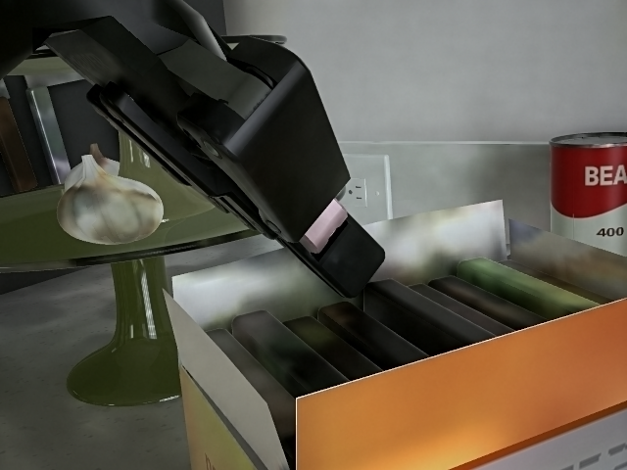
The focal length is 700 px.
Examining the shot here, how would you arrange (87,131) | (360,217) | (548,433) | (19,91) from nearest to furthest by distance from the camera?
(548,433), (19,91), (87,131), (360,217)

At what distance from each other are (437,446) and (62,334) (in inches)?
18.57

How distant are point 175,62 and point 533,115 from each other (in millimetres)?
575

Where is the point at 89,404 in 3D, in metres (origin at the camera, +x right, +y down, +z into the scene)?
(-0.140, 0.106, 0.440)

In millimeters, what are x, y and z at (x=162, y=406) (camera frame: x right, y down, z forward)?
(-92, 105, 429)

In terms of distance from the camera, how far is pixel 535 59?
66.5cm

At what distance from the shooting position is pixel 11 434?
411mm

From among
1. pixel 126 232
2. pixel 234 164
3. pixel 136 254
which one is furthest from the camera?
pixel 126 232

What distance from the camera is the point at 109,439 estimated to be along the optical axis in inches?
15.58

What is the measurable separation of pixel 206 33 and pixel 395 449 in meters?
0.11

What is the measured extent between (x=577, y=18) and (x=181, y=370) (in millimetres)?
551

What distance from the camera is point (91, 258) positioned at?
325 mm

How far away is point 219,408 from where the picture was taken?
19.3cm

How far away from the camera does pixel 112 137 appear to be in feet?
2.54

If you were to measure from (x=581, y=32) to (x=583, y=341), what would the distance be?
1.756ft

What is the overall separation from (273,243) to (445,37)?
11.40 inches

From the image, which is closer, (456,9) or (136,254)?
(136,254)

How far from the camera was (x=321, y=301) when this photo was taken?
24.3 cm

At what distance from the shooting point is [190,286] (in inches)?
8.65

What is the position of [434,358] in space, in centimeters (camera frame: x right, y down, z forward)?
(2.6, 2.7, 15.2)

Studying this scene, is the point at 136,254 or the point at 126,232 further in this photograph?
the point at 126,232

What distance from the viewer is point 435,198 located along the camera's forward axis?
2.458ft

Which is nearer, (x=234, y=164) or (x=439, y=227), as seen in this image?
(x=234, y=164)
